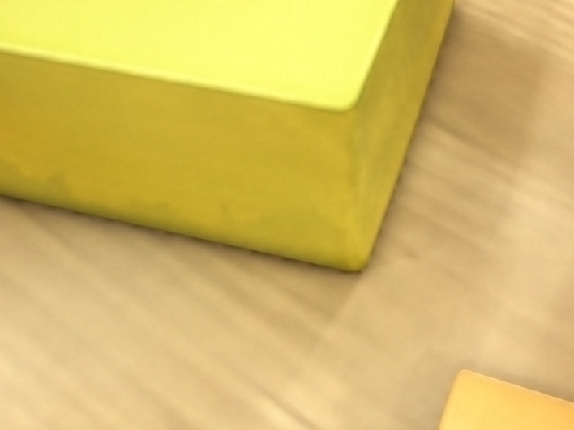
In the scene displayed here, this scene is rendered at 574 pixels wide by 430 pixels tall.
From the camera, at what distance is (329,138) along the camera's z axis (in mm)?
112

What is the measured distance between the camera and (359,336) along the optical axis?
0.429ft

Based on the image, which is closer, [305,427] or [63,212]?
[305,427]

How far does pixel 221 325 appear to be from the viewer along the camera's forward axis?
0.134m

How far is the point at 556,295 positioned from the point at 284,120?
5.6 cm

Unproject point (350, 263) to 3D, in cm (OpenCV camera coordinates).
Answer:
(1.1, 0.8, 13.5)

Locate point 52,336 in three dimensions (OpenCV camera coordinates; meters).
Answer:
(-0.038, 0.020, 0.135)

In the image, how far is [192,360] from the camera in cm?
13.0

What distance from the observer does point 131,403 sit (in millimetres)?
127

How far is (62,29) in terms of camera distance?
0.395 feet

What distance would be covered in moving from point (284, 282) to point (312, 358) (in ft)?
0.050

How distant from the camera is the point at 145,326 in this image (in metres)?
0.135

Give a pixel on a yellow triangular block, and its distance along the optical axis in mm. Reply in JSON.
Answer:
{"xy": [303, 128], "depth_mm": 112}

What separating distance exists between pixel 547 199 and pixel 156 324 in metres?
0.072

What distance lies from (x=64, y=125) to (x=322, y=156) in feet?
0.135

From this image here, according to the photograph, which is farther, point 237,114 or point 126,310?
point 126,310

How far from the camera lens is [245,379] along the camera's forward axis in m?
0.128
